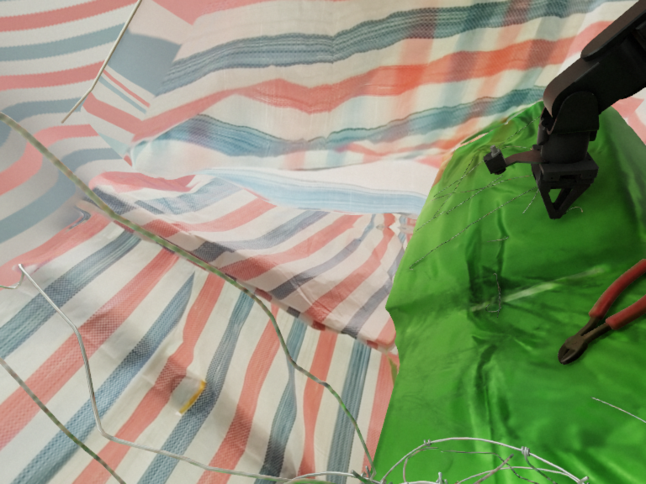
Input: Which of the spot at (598, 253) and the red handled pliers at (579, 346) is at the front, depth-wise?
[a] the red handled pliers at (579, 346)
[b] the spot at (598, 253)
Output: [a]
Input: Please determine whether the spot at (450, 162) is closer to the camera than the spot at (485, 397).
[a] Yes
[b] No
Output: [b]
Input: Which has the larger depth value, the spot at (89, 193) or the spot at (590, 337)?
[a] the spot at (89, 193)
[b] the spot at (590, 337)
Output: [b]
Input: If I'm looking through this camera, how far away is the spot at (624, 213)?
[a] 0.527 m
[b] 0.836 m
Output: [a]
Input: how far away is the spot at (508, 367) from the camera in this shot
[a] 1.266 m
[b] 0.795 m
[c] 0.500 m
Output: [c]
